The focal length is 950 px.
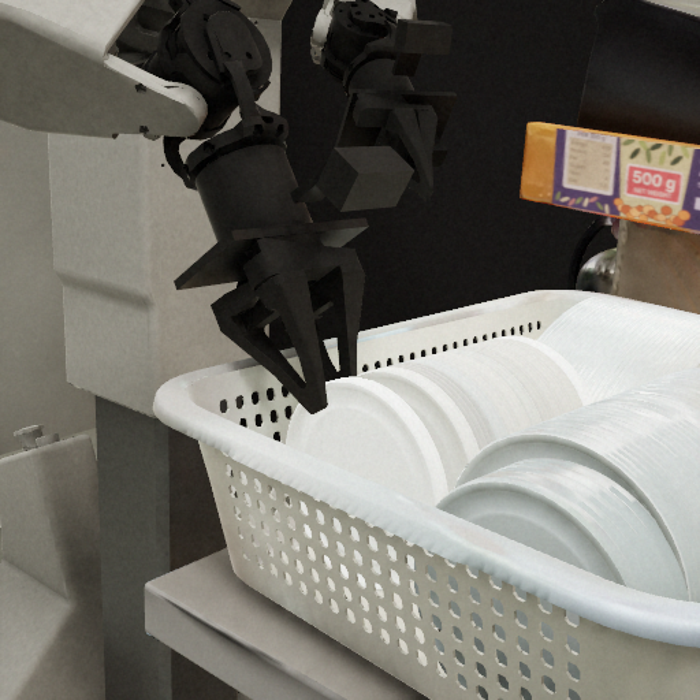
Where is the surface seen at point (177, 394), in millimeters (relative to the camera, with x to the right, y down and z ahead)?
(-95, 24, 522)

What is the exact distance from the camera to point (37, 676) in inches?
45.31

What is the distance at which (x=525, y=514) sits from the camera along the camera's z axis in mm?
404

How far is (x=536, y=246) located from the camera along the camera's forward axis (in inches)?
80.29

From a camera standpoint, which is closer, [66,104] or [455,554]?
[455,554]

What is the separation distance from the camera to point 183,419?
48.7 cm

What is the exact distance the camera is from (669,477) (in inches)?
16.36

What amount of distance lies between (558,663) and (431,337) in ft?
1.135

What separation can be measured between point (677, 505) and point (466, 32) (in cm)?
181.8

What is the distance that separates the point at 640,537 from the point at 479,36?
71.52 inches

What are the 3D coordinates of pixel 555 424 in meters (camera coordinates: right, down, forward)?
(0.097, 0.035, 0.447)

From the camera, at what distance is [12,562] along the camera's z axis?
1.278 m

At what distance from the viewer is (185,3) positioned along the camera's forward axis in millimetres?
556

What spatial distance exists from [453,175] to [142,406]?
1346 mm

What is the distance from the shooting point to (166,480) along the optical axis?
3.298ft

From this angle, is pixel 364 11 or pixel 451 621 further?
pixel 364 11

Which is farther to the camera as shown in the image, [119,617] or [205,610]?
[119,617]
